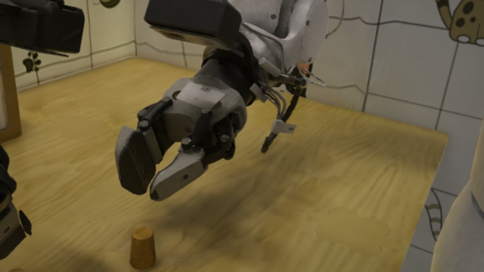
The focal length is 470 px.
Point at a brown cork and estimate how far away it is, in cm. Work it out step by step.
Pixel: (140, 261)
Edges: (142, 226), (142, 269)
Size in the image = 269 - 226 = 43 px
True size: about 3.6 cm
Depth = focal length * true size / size in the image = 470 * 3.6 / 43 = 39.3 cm
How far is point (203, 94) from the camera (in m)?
0.428
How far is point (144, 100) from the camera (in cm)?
75.3
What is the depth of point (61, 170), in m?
0.538
